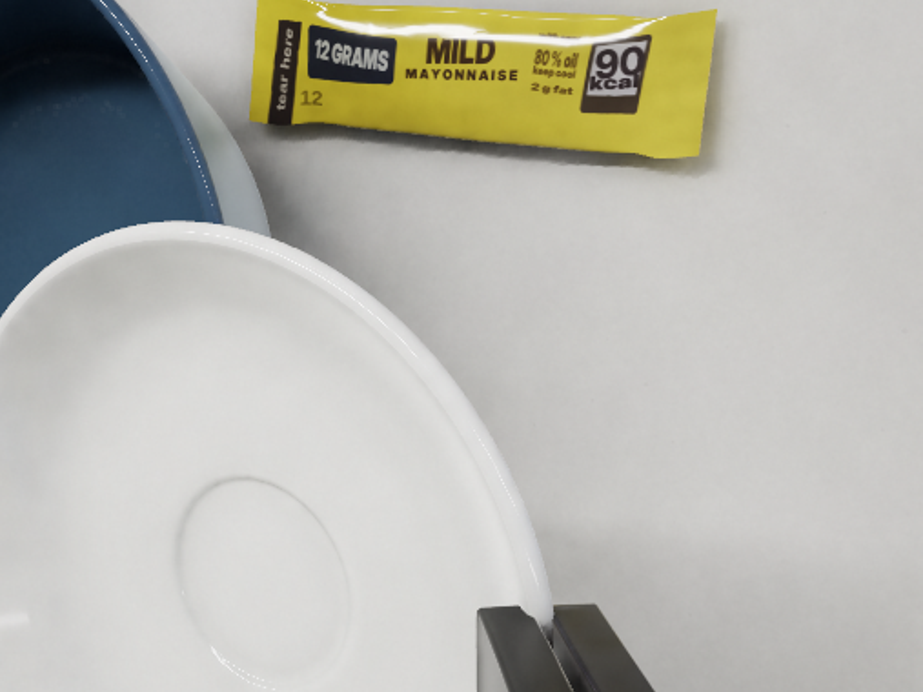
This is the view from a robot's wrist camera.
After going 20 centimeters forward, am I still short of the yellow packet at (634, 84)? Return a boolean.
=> false
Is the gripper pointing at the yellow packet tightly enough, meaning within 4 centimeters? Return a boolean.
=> false
